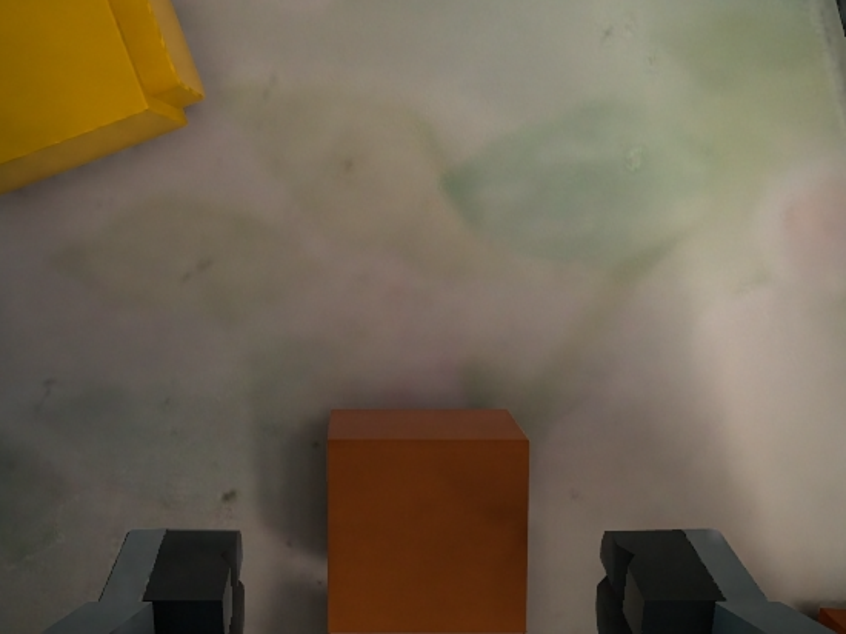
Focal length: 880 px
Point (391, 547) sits 17 millimeters from the gripper's fingertips.
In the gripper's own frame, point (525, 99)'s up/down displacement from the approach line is 58 millimeters up.
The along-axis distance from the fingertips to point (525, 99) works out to 53 millimeters.
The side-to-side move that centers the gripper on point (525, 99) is 21 millimeters right.
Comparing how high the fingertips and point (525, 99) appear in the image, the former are lower.
